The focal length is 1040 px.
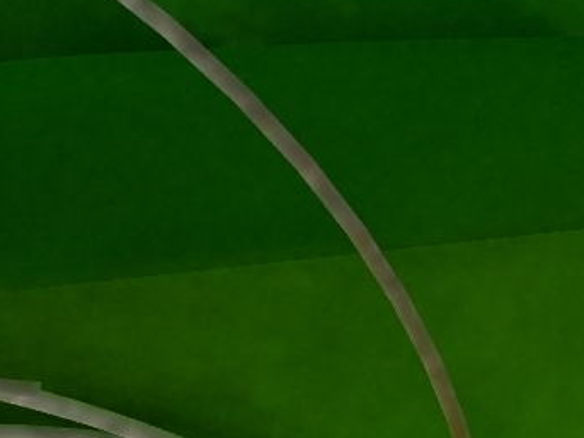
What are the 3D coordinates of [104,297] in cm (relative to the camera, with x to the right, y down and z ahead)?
(-2.2, 0.9, 12.7)

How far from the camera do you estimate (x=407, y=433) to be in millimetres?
132

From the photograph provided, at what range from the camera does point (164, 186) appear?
0.147 metres

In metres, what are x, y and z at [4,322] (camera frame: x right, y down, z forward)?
(-0.034, 0.013, 0.131)

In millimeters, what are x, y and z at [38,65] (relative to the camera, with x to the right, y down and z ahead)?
(-48, -29, 208)

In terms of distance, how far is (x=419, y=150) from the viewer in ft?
0.469

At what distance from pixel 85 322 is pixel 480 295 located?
0.048m

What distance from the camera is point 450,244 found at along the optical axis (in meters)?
0.120

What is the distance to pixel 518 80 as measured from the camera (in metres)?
0.159

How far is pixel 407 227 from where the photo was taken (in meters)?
0.124

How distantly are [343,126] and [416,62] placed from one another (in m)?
0.027

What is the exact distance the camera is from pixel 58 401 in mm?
123

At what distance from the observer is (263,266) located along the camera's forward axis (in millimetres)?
124

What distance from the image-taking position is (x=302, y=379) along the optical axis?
130 mm
